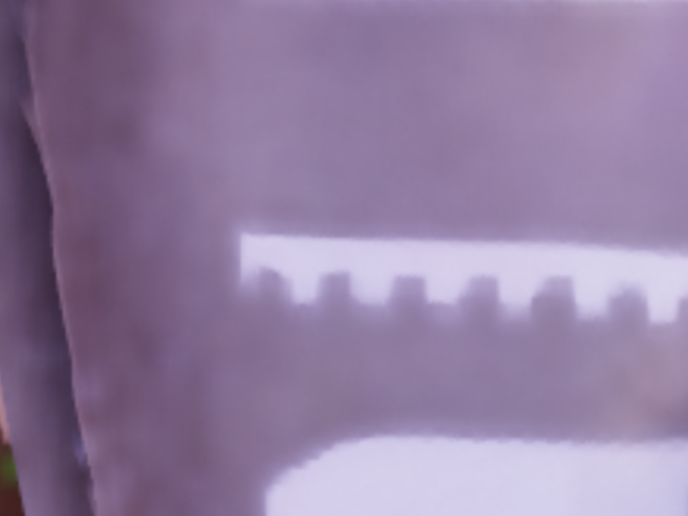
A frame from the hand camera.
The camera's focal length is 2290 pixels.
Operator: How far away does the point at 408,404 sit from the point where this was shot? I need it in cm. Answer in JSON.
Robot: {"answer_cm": 12.5}
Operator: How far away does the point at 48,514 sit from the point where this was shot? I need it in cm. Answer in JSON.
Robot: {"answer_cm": 14.8}
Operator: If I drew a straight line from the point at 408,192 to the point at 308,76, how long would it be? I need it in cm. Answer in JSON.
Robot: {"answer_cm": 0.8}
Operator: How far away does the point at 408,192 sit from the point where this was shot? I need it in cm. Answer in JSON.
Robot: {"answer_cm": 12.3}
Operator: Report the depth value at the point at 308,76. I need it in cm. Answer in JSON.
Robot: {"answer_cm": 12.3}
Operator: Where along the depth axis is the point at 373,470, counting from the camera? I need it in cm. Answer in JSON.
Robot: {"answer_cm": 12.7}
